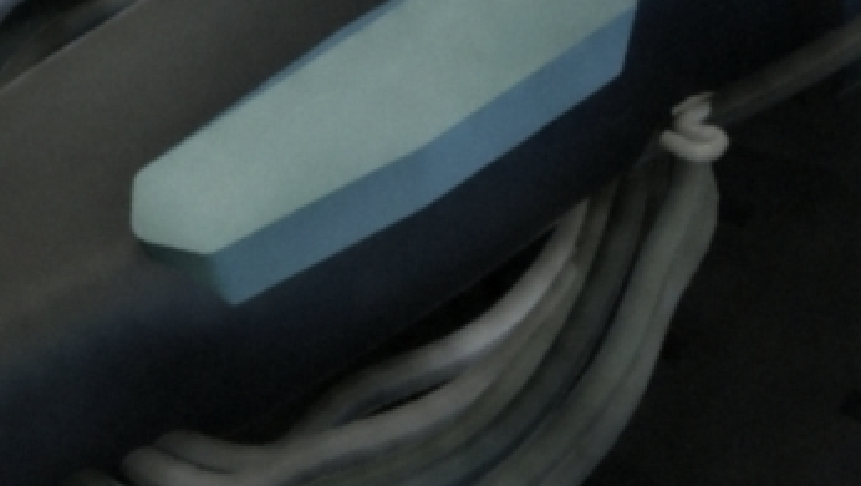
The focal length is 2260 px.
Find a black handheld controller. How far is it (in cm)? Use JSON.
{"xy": [23, 290], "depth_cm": 24.9}
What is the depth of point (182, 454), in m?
0.26
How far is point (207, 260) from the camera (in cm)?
24.7
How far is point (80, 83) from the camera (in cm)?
27.1
